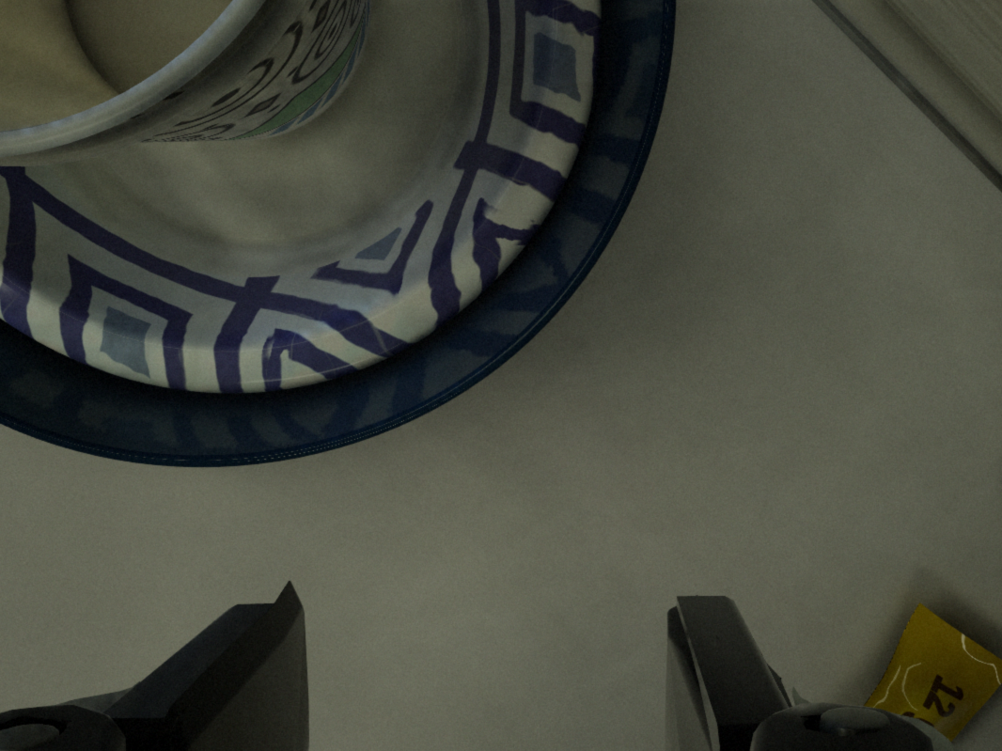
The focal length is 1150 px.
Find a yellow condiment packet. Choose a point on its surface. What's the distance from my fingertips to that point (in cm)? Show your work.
Where the fingertips would meet: at (488, 695), depth ≈ 12.0 cm
Yellow condiment packet: at (933, 684), depth ≈ 28.0 cm
Ahead = object depth - fingertip depth = 28.0 - 12.0 = 16.0 cm
Right of the fingertips ≈ 9.8 cm
Down from the fingertips ≈ 4.2 cm
Total distance = √(ahead² + right² + down²) = √(16.0² + 9.8² + 4.2²) = 19.2 cm
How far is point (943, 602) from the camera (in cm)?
28.8
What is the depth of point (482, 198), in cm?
23.0
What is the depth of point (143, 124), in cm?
14.6
